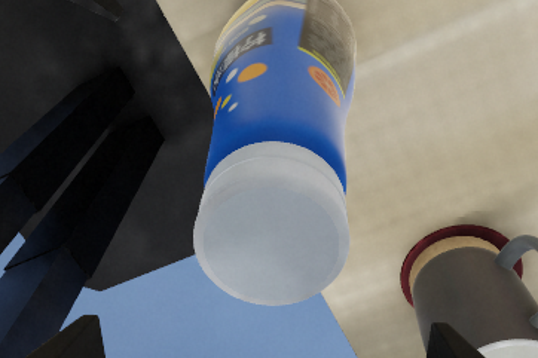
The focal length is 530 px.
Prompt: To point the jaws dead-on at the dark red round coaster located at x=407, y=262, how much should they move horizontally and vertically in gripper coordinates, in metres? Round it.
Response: right 0.09 and down 0.17

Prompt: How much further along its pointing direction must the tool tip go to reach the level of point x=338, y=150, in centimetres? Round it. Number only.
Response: 6

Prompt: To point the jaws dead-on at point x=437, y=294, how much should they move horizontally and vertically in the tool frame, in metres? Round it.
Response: right 0.10 and down 0.16

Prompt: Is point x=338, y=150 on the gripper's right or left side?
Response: right

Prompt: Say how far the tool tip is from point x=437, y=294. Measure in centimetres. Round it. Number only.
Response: 27

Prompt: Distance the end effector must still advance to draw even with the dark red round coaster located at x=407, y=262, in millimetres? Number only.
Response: 243

